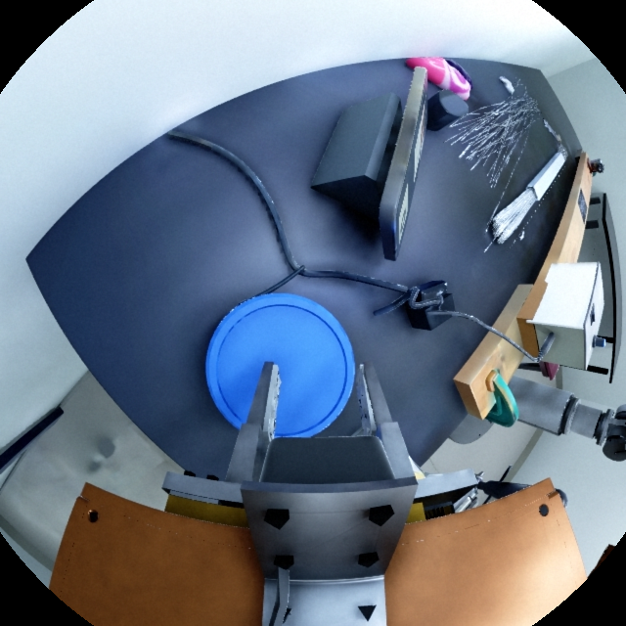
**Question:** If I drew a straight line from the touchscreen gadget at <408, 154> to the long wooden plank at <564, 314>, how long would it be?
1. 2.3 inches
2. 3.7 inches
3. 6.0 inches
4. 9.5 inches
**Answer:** 4.

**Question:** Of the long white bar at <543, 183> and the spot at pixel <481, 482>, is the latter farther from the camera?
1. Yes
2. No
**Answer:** 2.

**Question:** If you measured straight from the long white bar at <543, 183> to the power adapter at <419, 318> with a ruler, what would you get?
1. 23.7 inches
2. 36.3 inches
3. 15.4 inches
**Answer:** 3.

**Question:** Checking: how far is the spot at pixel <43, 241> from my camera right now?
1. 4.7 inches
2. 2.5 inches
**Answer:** 1.

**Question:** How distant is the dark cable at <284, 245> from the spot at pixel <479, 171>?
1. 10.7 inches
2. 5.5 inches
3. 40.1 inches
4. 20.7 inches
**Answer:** 1.

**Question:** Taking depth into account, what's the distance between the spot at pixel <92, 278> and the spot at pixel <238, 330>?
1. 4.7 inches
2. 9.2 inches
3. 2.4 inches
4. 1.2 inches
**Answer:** 1.

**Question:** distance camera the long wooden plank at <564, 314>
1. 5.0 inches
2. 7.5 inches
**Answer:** 2.

